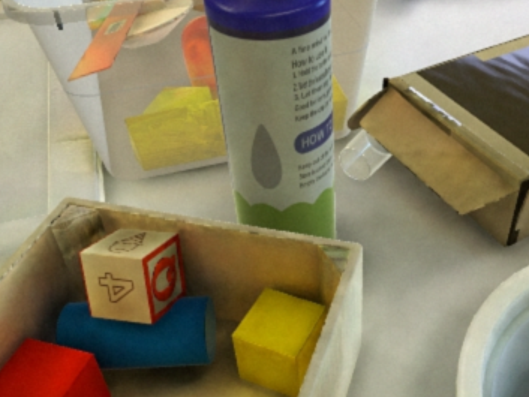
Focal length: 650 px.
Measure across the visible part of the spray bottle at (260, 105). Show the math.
Actual size ≈ 4.8 cm
Edge pixels: (220, 107), (332, 104)
Apparent size = sqrt((332 - 220)^2 + (107 - 104)^2) = 112 px
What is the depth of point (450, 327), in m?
0.309
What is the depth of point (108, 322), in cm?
26.7
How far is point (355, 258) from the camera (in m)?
0.253
